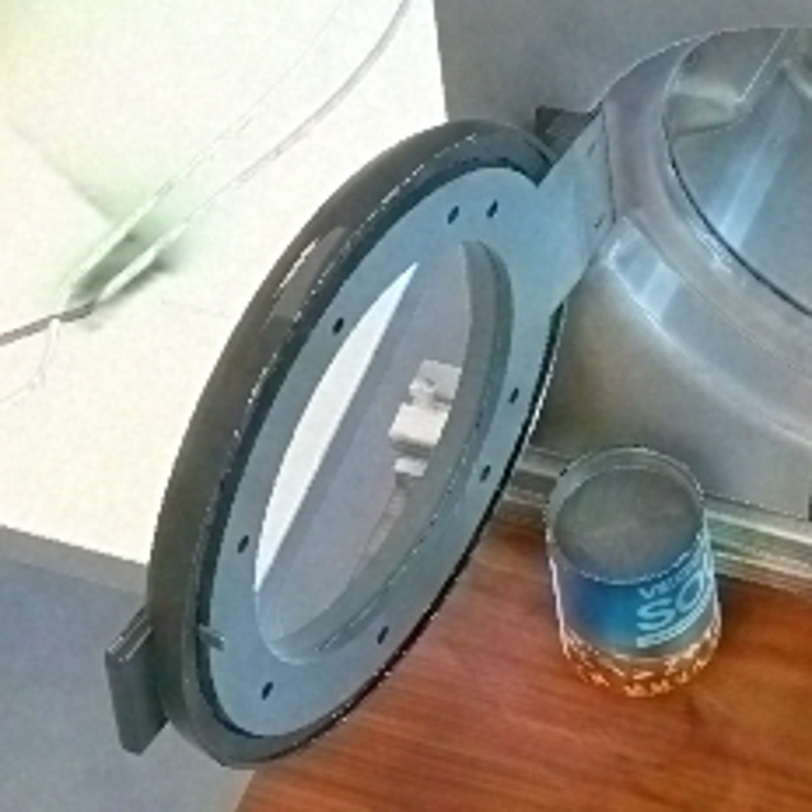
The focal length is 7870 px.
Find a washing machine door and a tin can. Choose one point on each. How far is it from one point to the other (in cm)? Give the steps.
Washing machine door: pixel (288, 505), depth ≈ 284.6 cm
Tin can: pixel (617, 628), depth ≈ 304.0 cm
Gap across the image ≈ 12.7 cm
Depth gap = 304.0 − 284.6 = 19.4 cm
Straight-line distance = √(gap across the image² + depth gap²) = √(12.7² + 19.4²) = 23.2 cm
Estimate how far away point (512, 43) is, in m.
2.91
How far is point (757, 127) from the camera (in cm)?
306.0
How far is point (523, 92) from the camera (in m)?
2.93
